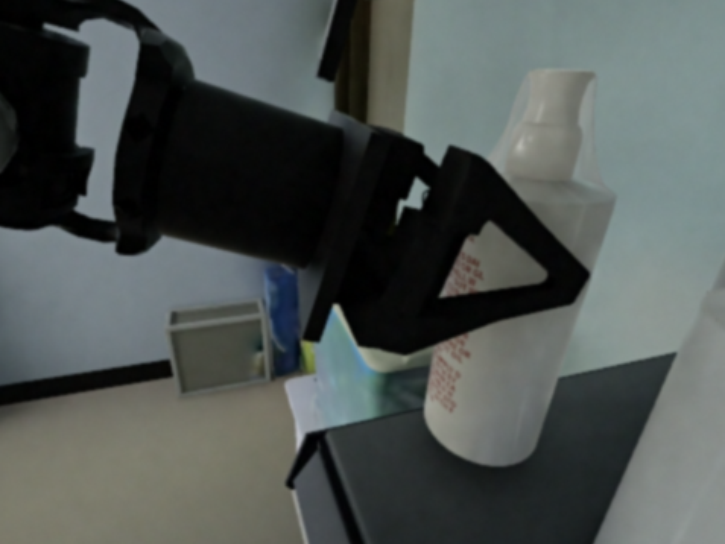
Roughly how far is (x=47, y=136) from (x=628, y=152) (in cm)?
56.1

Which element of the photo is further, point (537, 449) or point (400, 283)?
point (537, 449)

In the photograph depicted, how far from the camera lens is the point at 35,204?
12.7 cm

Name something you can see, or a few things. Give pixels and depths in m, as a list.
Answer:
- grey crate [210,342]: 1.796 m

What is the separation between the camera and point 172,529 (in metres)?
1.307

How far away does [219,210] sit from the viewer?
0.129 meters

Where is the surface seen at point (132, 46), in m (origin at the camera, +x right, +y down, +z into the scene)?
(-0.819, -0.801, 1.404)

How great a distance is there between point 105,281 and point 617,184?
184.5cm

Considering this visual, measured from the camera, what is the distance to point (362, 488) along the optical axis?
208mm

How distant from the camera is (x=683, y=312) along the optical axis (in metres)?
0.464

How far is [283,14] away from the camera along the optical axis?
152.9cm

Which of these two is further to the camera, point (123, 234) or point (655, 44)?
point (655, 44)

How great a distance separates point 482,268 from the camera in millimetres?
168

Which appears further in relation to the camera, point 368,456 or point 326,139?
point 368,456

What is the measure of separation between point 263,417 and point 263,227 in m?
1.812

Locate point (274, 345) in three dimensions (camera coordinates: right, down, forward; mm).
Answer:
(-424, 352, 1920)

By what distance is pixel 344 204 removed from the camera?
0.116m

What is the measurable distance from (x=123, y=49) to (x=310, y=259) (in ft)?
5.555
